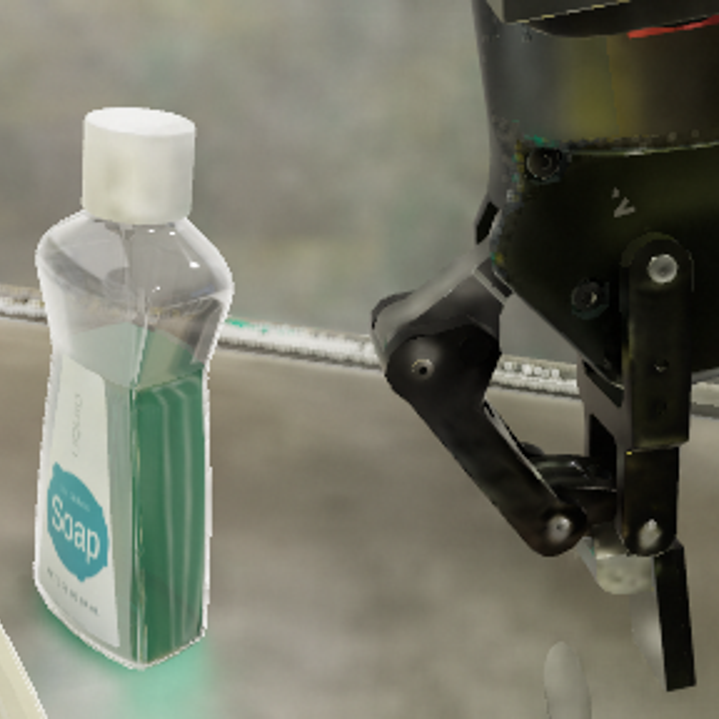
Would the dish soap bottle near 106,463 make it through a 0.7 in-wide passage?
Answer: no
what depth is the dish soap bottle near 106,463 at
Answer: I'd say 9.5 in.
